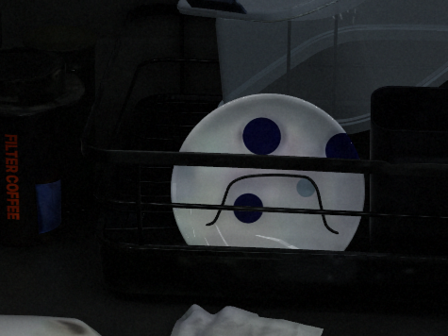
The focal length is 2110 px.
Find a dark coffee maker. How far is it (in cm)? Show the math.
Pixel: (1, 99)
Edge pixels: (20, 47), (20, 247)
Apparent size = 247 - 47 = 200 px
True size ≈ 15.2 cm
Depth = focal length · true size / apparent size = 2110 · 15.2 / 200 = 160.4 cm
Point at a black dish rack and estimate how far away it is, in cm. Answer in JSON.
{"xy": [131, 210], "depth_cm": 163.0}
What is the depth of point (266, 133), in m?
1.518
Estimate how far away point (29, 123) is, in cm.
156.2
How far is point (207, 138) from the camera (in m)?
1.515
